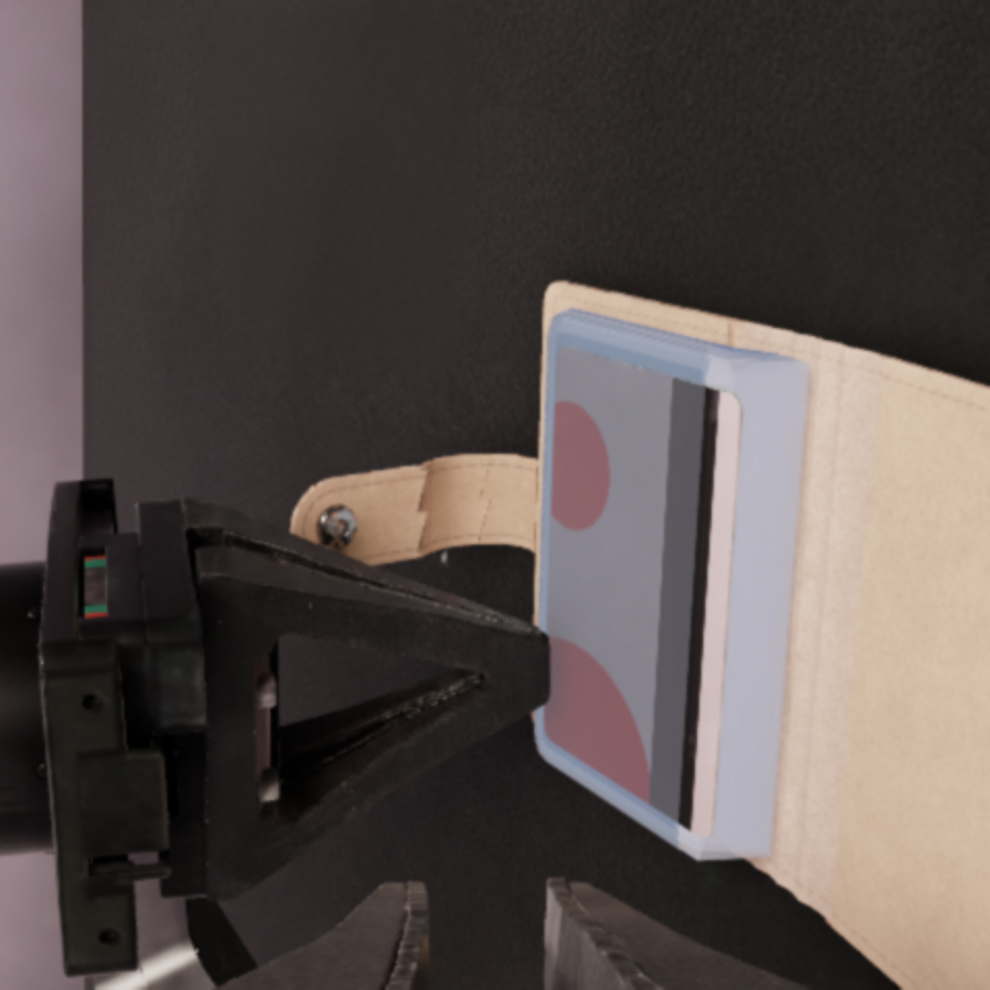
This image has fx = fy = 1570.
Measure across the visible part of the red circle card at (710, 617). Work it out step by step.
Real size ≈ 8.6 cm
Edge pixels: (697, 836), (724, 390)
Size in pixels = √((724 - 697)² + (836 - 390)²) = 447 px
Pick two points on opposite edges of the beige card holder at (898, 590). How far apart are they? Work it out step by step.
Real size ≈ 10.0 cm
Edge pixels: (666, 841), (818, 338)
Size in pixels = √((818 - 666)² + (841 - 338)²) = 525 px
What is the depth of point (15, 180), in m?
0.644
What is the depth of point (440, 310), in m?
0.380
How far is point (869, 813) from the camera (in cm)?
26.9
